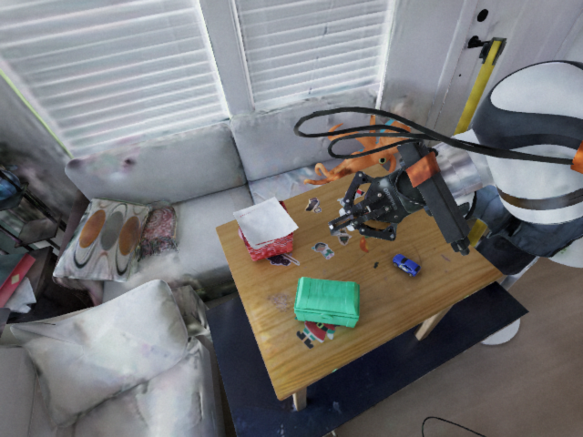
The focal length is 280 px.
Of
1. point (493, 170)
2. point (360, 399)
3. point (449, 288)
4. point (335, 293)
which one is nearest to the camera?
point (493, 170)

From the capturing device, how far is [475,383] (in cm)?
132.7

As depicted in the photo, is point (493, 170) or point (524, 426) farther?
point (524, 426)

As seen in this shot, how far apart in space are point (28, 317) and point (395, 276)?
152.1 cm

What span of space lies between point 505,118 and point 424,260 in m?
0.53

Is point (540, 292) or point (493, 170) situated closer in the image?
point (493, 170)

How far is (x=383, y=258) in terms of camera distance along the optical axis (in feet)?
2.43

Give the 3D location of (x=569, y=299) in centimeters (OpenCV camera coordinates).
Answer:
(153.9, 45.1, 154.2)

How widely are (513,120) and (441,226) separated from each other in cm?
13.8

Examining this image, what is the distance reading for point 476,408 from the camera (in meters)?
1.27

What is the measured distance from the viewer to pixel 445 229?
34.6cm

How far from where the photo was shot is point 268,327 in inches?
25.54

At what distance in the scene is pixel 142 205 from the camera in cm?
158.4

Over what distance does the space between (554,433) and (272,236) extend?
153.3 cm

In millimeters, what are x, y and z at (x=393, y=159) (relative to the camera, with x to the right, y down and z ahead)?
(609, -349, 1658)

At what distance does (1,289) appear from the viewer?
46.84 inches

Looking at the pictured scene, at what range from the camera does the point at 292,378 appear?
577mm
